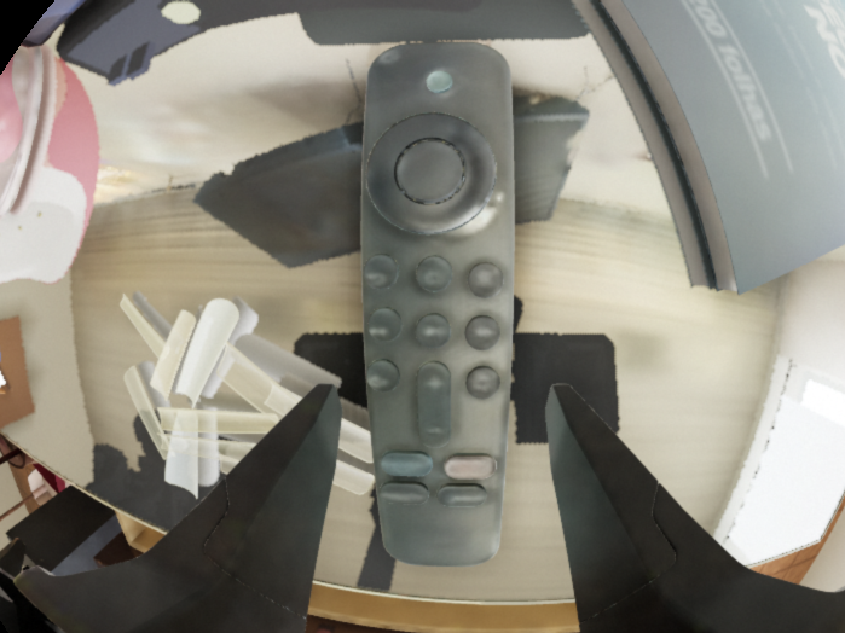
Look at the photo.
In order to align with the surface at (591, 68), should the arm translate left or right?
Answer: The answer is right.
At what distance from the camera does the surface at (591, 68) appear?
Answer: 8cm from the camera.
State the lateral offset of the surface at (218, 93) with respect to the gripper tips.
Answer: 8cm to the left.
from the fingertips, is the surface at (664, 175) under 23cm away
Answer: yep
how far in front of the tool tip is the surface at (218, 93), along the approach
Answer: Estimated 6cm.
